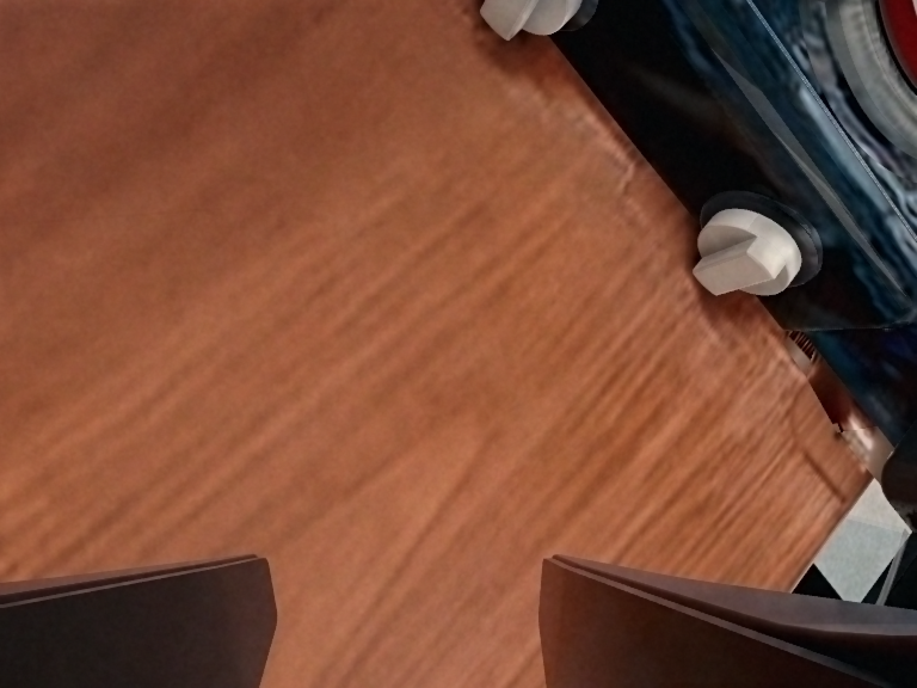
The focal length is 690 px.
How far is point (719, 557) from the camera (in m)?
0.207
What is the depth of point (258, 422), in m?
0.161
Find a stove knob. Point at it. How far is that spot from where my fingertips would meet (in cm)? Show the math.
Where the fingertips would meet: at (407, 585), depth ≈ 9.0 cm
Stove knob: at (730, 258), depth ≈ 18.2 cm
Ahead = object depth - fingertip depth = 18.2 - 9.0 = 9.2 cm
Right of the fingertips ≈ 7.8 cm
Down from the fingertips ≈ -5.4 cm
Total distance = sqrt(ahead^2 + right^2 + down^2) = sqrt(9.2^2 + 7.8^2 + (-5.4)^2) = 13.2 cm
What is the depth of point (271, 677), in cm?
16.2
